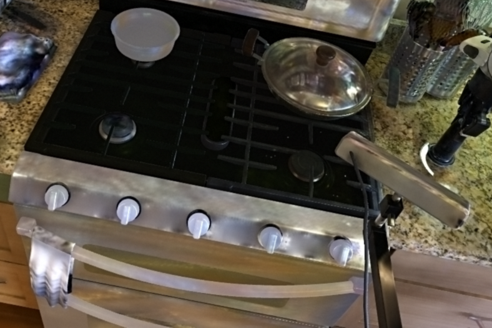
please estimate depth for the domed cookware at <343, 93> 1102 mm
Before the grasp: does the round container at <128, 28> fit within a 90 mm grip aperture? no
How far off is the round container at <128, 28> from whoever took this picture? 1278 mm
